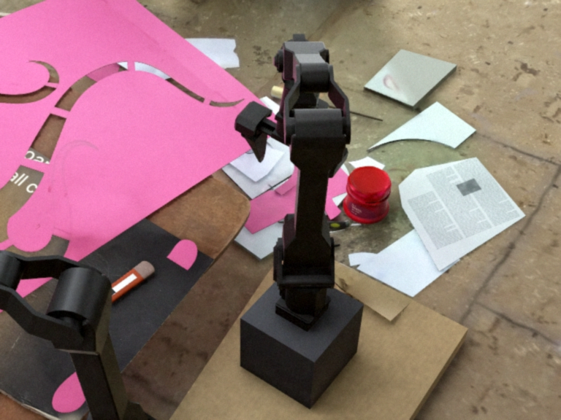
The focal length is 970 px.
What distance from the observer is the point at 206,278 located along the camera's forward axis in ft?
5.825

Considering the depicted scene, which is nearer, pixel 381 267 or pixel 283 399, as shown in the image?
pixel 283 399

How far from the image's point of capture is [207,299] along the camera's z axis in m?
1.741

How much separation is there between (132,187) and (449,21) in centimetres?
108.5

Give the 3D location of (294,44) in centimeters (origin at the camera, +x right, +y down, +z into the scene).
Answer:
(2.1, -24.5, 143.2)

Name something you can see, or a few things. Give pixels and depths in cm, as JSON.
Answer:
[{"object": "newspaper sheet", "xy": [469, 210], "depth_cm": 191.6}, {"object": "grey rectangular slab", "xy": [413, 76], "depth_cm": 219.0}, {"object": "white paper", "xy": [412, 276], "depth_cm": 179.2}, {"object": "large pink stencil sheet", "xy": [114, 177], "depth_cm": 163.8}]

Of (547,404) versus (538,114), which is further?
(538,114)

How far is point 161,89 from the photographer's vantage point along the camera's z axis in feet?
5.772

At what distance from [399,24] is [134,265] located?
110.8 cm

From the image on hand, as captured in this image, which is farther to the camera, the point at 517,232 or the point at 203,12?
the point at 203,12

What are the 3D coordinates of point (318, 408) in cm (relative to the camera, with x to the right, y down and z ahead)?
(6.1, 31.9, 154.9)

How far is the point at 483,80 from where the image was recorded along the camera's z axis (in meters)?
2.215

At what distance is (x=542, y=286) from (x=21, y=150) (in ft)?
3.172

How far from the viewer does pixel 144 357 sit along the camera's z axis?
1648 millimetres

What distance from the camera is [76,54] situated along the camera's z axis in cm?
178.1

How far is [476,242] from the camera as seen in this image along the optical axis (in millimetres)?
1855

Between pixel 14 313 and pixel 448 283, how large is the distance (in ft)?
3.214

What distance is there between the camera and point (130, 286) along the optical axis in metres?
1.517
